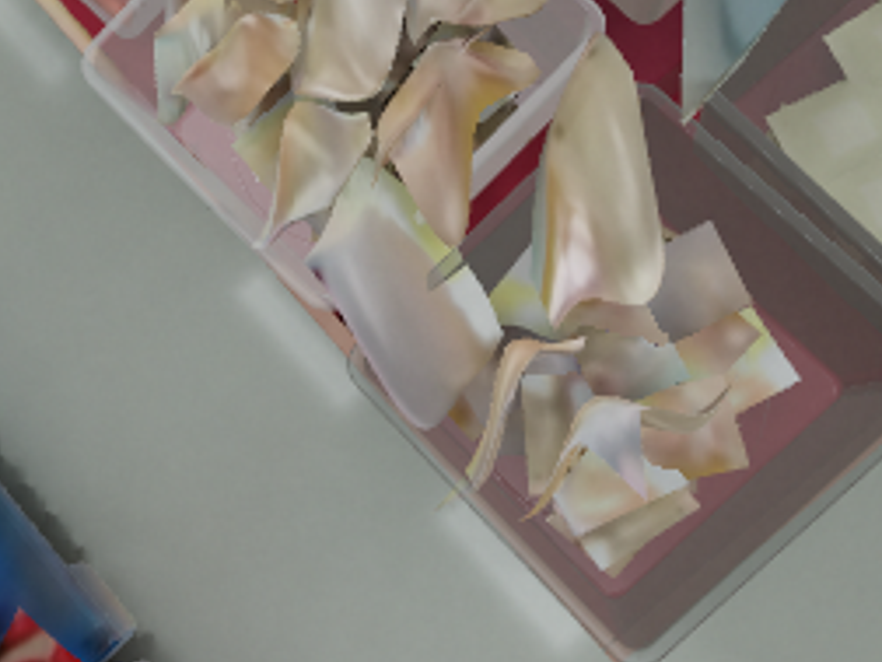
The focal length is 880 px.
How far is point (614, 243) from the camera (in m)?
0.588
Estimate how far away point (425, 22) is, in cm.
63.3
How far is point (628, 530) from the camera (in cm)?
67.5
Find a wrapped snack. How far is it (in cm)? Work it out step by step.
Pixel: (365, 260)
Endpoints: (339, 196), (465, 385)
Size in the image = √((465 − 339)² + (385 − 196)²) = 227 px
Real size ≈ 16.1 cm
Depth = focal length × real size ÷ size in the image = 880 × 16.1 ÷ 227 = 62.4 cm
